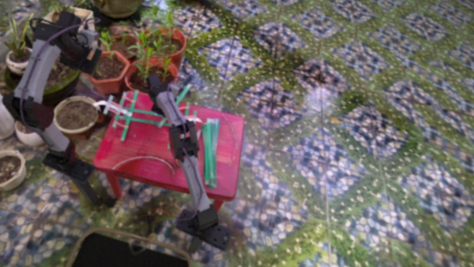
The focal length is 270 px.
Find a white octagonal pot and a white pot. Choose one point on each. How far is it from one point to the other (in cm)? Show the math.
White octagonal pot: pixel (9, 163), depth ≈ 153.5 cm
White pot: pixel (18, 51), depth ≈ 162.3 cm
Difference in the image plane ≈ 65.1 cm
Depth difference = 162.3 − 153.5 = 8.8 cm
Distance = √(difference in the image plane² + depth difference²) = √(65.1² + 8.8²) = 65.7 cm
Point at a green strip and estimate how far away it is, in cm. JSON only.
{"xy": [206, 176], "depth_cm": 118.2}
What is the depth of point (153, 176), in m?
1.174
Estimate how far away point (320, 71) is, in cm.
240.7
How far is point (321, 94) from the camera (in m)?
2.256
